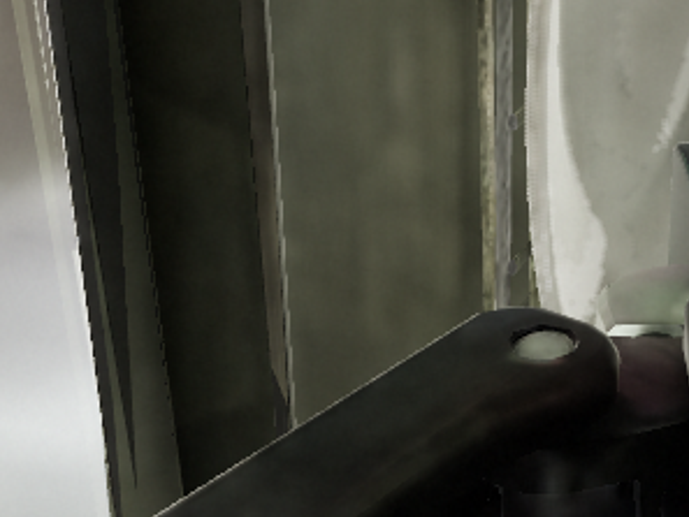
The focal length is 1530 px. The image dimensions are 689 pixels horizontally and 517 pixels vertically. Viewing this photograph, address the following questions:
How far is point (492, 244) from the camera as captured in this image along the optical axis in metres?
0.34

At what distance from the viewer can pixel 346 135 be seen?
0.27 metres

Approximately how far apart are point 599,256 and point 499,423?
0.463 feet

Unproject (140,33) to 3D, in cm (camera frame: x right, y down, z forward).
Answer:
(-3.0, -3.3, 22.4)

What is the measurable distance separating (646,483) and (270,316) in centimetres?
13.0

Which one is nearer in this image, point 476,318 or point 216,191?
point 476,318

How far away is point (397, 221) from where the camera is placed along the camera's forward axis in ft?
0.99

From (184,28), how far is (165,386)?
2.41 inches

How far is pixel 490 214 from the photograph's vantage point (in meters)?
0.33

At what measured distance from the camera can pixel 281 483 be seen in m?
0.10

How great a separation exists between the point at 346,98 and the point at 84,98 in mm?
62

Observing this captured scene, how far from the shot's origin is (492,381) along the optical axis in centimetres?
11.3

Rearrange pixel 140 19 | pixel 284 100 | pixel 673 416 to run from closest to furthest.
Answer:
pixel 673 416 < pixel 140 19 < pixel 284 100

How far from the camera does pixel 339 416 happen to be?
4.31 inches

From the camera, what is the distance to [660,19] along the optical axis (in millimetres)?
264

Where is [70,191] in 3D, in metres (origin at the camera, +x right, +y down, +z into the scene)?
(-0.038, -0.010, 0.219)

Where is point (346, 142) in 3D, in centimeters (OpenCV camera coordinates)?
(0.0, -2.1, 27.2)

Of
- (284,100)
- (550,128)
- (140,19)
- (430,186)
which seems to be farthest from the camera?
(430,186)

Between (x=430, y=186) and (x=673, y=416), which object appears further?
(x=430, y=186)

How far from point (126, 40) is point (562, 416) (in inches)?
5.15

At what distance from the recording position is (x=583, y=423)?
113 millimetres
